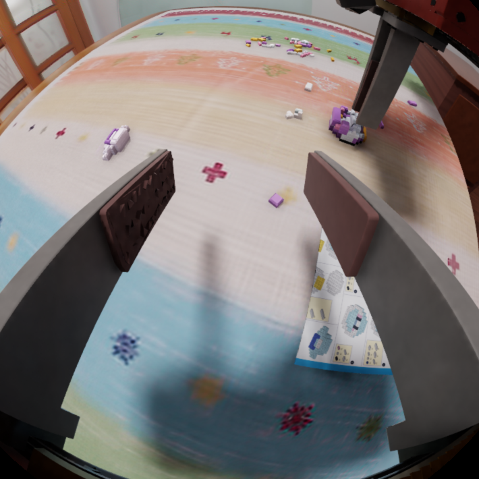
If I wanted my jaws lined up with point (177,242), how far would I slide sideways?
4 cm left
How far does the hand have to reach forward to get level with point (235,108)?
about 15 cm
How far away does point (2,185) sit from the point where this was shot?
about 19 cm
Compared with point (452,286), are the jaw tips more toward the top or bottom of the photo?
top
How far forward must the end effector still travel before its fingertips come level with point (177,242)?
about 3 cm
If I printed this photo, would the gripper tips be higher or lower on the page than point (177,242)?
higher
